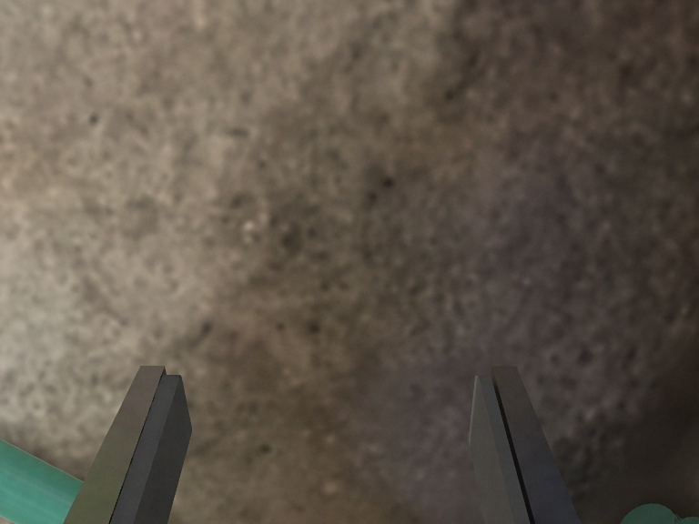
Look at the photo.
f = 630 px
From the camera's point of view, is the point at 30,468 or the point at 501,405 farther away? point at 30,468
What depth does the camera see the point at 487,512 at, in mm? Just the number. 97
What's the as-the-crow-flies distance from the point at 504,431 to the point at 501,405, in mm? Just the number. 7
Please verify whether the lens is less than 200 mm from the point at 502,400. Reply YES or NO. YES
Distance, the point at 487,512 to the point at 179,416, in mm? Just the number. 52
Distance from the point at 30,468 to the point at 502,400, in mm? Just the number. 209
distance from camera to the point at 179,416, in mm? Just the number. 104
